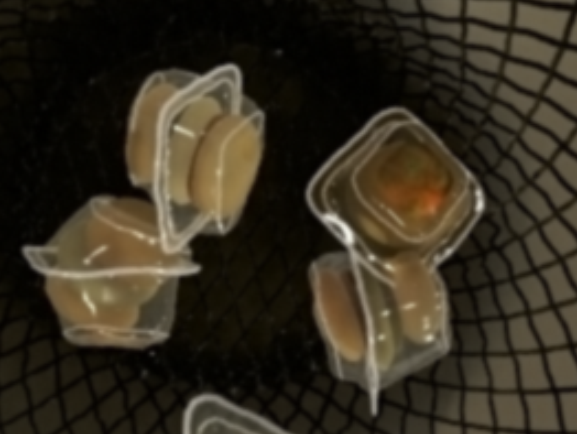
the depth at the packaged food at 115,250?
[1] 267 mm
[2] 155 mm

2

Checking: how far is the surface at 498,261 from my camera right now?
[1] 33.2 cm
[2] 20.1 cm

2

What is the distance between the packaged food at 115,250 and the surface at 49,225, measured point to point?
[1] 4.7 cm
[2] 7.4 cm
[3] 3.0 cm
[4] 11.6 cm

1

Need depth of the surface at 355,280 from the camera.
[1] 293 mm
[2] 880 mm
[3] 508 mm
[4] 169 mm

4

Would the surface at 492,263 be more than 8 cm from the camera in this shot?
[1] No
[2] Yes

2

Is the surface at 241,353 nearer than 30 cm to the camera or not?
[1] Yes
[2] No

1

